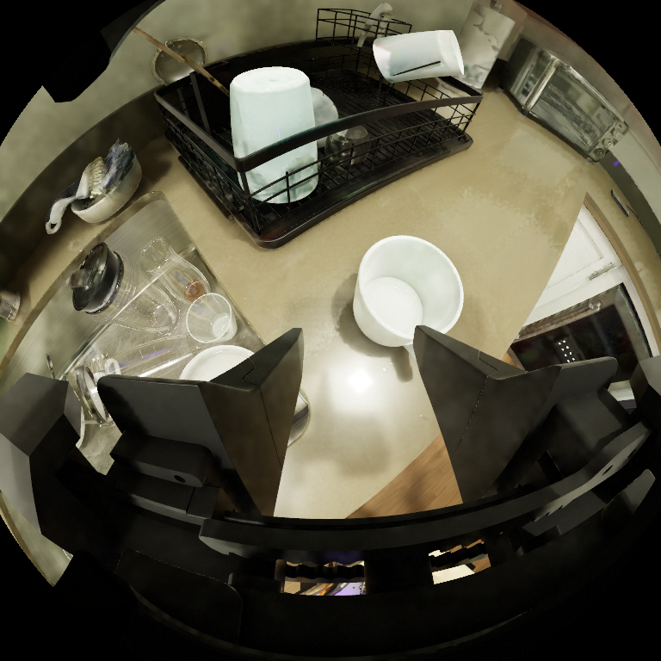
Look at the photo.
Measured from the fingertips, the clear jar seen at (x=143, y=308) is 0.347m away.
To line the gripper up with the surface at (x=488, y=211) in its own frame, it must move 0.070m up.
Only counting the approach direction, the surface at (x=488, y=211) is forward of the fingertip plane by 0.270m.
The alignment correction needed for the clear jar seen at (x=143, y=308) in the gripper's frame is 0.283m to the left and 0.059m down.
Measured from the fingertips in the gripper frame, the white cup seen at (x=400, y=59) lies 0.083m to the right, 0.288m up and 0.259m forward.
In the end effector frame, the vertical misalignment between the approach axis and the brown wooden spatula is 0.257m up.
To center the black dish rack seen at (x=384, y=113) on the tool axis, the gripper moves 0.042m to the right and 0.161m up.
